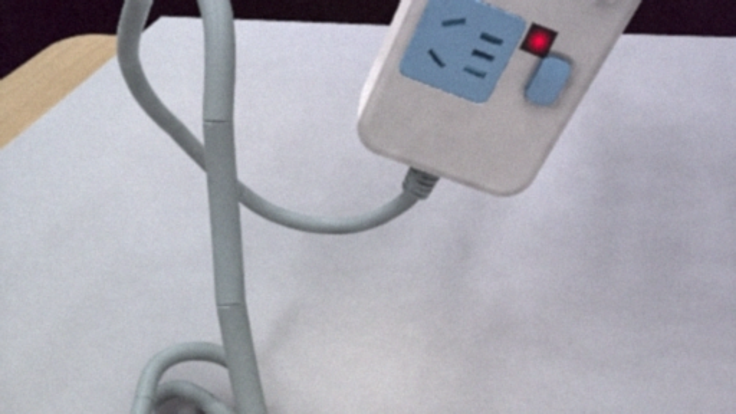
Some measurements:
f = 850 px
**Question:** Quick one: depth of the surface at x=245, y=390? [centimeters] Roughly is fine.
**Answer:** 19 centimeters from the camera.

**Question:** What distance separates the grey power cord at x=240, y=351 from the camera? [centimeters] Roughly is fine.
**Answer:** Roughly 19 centimeters.

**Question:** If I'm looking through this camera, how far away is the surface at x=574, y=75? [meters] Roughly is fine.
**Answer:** The surface at x=574, y=75 sits about 0.29 meters away.

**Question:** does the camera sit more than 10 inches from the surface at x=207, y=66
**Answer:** No.

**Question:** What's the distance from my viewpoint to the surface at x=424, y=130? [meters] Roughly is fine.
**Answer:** Roughly 0.30 meters from the viewpoint.

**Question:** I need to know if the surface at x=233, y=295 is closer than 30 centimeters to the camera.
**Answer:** Yes.

